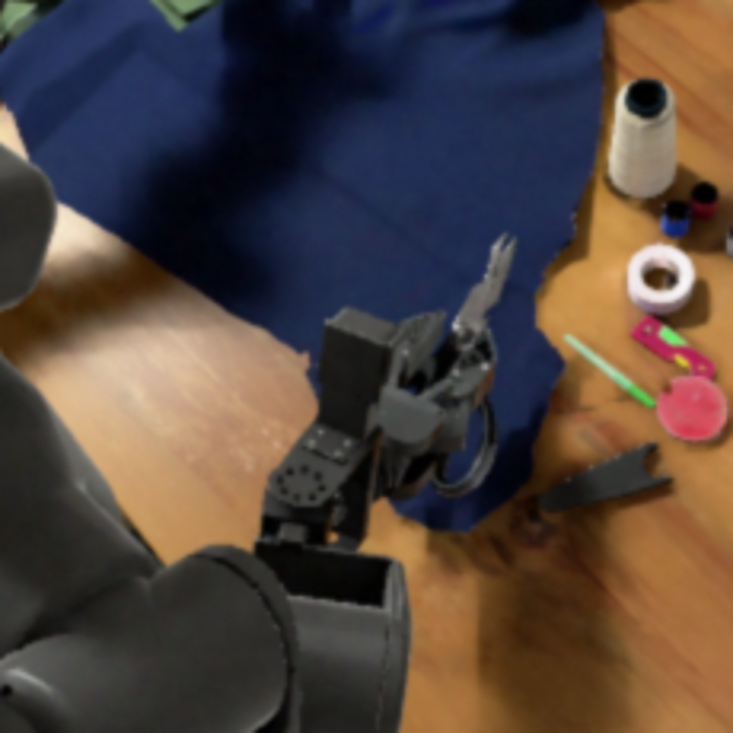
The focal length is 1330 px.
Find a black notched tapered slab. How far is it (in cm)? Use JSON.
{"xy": [594, 479], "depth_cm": 104.2}
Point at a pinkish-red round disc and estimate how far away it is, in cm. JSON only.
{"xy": [686, 422], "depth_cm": 105.4}
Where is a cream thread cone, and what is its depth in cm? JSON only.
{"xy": [629, 160], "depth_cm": 110.7}
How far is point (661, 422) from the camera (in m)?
1.06
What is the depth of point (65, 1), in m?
1.32
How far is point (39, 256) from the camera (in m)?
0.61
